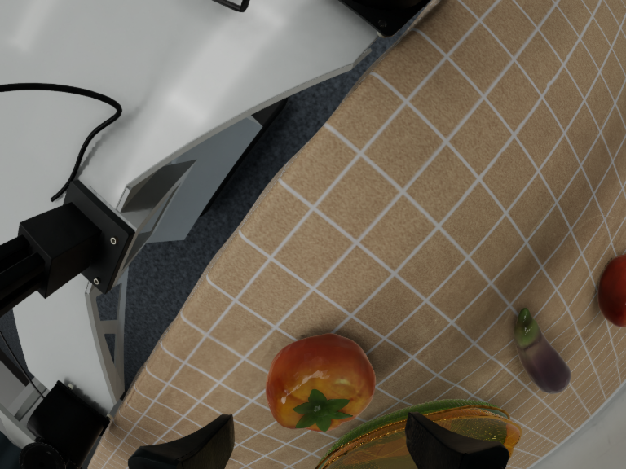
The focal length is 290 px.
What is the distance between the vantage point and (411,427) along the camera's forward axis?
0.134m

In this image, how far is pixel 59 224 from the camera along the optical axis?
158 millimetres

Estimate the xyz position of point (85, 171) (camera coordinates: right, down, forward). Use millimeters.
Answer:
(-188, -52, 185)

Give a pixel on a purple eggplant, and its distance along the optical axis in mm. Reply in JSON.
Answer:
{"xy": [546, 365], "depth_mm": 206}

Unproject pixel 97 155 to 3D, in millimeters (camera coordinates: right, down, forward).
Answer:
(-171, -62, 182)

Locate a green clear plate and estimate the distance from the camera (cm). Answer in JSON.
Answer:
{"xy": [396, 416], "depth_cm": 23.1}

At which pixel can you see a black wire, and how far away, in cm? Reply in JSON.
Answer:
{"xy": [36, 87], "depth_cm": 9.9}

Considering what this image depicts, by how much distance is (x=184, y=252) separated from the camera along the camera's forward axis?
1015mm

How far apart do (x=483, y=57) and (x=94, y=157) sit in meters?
0.306

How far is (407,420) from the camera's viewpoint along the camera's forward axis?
0.462ft

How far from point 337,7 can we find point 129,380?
1.816 meters

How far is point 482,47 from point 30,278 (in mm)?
346

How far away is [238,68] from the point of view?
166 millimetres

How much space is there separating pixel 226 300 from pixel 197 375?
0.102 metres

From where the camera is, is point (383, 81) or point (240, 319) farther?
point (240, 319)

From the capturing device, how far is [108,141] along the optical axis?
0.586ft

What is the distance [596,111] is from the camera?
16.2 cm

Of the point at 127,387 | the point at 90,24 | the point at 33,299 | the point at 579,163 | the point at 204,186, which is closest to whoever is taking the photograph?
the point at 90,24

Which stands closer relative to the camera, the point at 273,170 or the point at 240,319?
the point at 240,319

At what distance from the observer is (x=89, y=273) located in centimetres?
20.4
